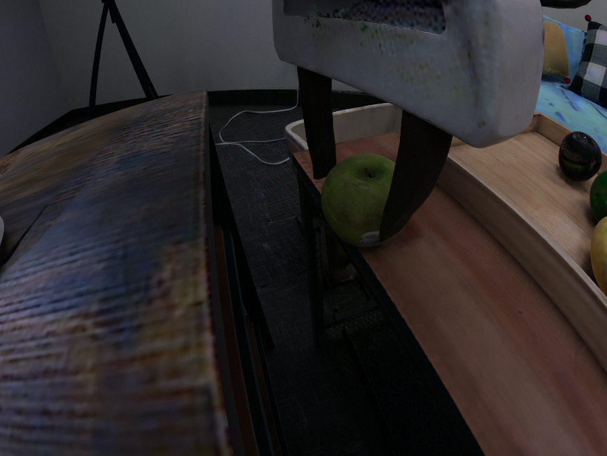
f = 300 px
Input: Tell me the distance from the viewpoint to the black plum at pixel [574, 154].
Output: Close to 255 millimetres.
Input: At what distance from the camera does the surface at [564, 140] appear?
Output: The depth is 271 millimetres.
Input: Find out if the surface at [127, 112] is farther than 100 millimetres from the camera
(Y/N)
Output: Y.
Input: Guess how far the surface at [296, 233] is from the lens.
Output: I'd estimate 963 millimetres.
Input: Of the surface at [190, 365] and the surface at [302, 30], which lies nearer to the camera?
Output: It looks like the surface at [190, 365] is nearer.
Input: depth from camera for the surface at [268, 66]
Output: 1702 millimetres, roughly.
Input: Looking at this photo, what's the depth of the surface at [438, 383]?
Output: Its depth is about 156 millimetres.
